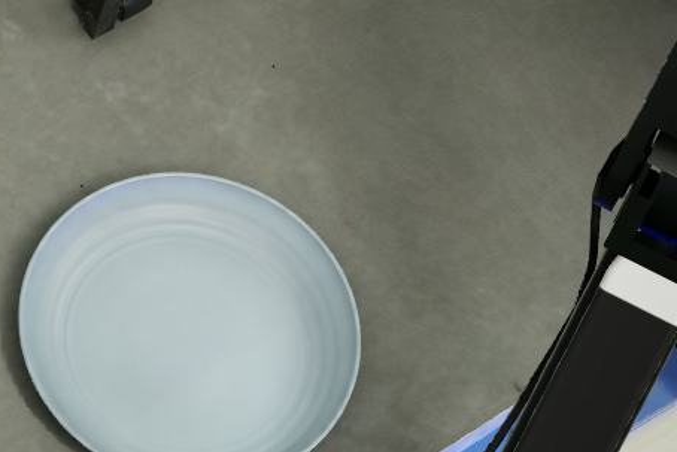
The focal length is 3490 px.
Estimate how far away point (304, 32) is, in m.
2.086
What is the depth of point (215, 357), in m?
1.975
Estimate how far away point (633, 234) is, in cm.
170.4
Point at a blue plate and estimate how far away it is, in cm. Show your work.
Pixel: (208, 375)
Edge pixels: (34, 252), (344, 407)
Apparent size = sqrt((344 - 34)^2 + (407 - 252)^2) = 347 px
True size ≈ 19.5 cm
Distance = focal length * true size / apparent size = 3490 * 19.5 / 347 = 196.1 cm
